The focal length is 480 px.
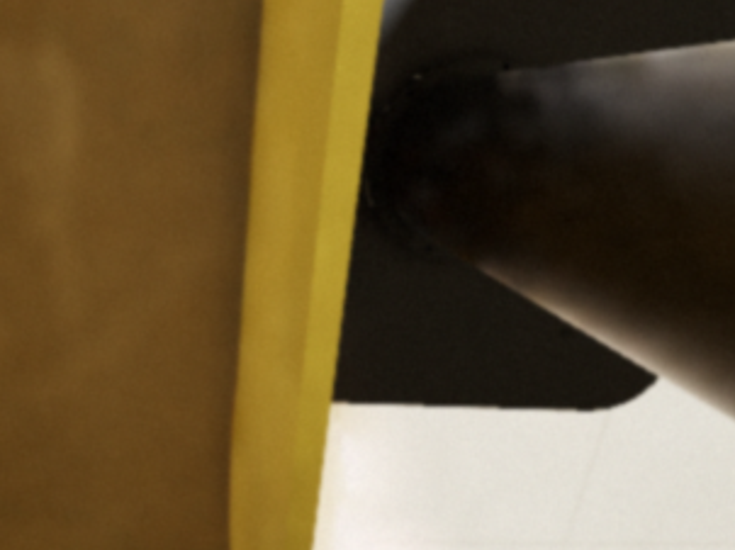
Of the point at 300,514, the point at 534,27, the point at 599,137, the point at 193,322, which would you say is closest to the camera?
the point at 300,514

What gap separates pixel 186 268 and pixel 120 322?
0.079ft

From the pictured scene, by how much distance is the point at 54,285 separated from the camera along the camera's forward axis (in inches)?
4.27

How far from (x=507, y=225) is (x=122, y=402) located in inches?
9.38

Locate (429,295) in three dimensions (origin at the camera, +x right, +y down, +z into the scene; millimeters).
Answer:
(48, 22, 562)

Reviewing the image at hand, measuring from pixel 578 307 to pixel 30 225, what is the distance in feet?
0.822

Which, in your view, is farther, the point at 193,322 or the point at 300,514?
the point at 193,322

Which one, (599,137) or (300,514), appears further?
(599,137)

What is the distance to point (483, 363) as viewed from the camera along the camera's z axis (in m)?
0.613

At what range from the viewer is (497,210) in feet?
1.027

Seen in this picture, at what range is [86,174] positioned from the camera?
0.103m

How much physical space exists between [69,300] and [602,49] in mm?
546

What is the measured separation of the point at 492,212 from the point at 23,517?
0.282 metres

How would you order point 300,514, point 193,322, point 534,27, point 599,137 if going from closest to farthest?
point 300,514
point 193,322
point 599,137
point 534,27

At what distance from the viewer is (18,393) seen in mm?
114

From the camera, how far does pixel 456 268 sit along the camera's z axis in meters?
0.561

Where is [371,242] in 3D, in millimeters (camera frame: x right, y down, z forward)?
(-12, -35, 520)

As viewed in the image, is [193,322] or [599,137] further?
[599,137]

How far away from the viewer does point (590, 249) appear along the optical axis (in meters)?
0.249

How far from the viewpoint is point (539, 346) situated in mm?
626

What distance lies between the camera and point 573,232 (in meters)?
0.258

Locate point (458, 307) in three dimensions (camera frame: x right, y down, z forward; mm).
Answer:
(79, 35, 578)

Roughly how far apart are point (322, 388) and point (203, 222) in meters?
0.085
